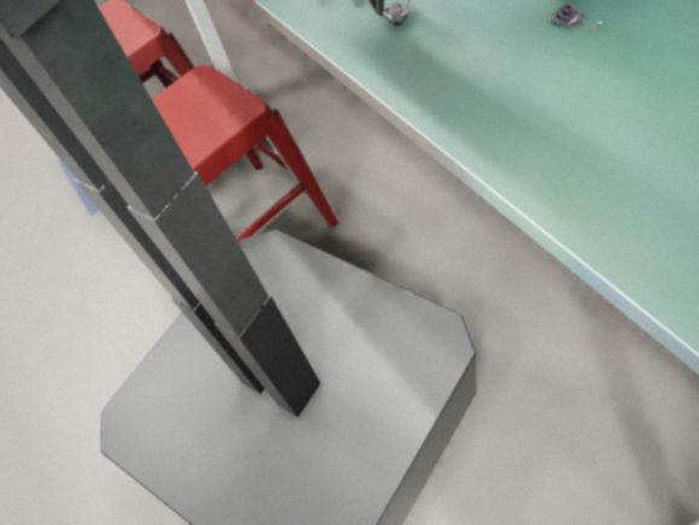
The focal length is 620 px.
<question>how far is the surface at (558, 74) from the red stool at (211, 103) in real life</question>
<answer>around 2.7 feet</answer>
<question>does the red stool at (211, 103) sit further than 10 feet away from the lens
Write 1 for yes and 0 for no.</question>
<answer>0</answer>
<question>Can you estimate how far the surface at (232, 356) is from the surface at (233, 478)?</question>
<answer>around 0.8 feet</answer>
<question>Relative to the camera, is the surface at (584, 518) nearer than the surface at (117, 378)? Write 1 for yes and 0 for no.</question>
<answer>1</answer>
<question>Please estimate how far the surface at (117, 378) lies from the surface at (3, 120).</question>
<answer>around 4.2 feet</answer>
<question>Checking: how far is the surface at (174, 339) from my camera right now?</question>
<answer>around 4.4 feet</answer>
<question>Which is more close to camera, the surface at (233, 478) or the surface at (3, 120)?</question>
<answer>the surface at (233, 478)</answer>
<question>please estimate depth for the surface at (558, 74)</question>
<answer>around 2.8 feet</answer>
